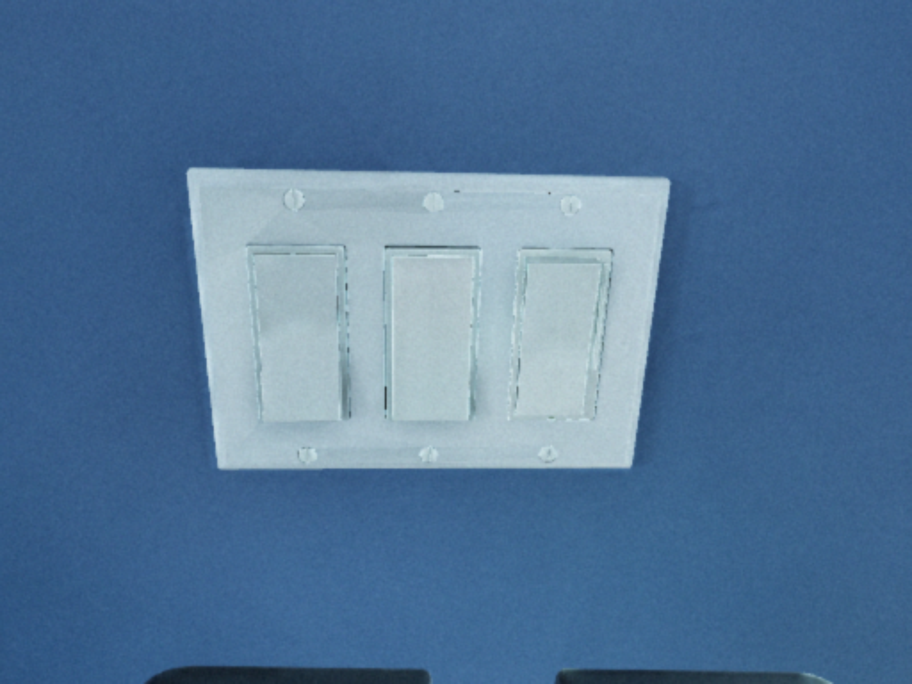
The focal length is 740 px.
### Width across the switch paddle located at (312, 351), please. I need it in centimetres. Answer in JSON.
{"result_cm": 2.8}

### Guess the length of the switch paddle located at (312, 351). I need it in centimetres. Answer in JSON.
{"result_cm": 6.2}

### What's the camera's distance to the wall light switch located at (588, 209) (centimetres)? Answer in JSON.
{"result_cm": 25.1}

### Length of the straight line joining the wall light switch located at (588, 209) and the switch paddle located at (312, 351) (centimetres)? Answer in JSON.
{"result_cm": 10.8}

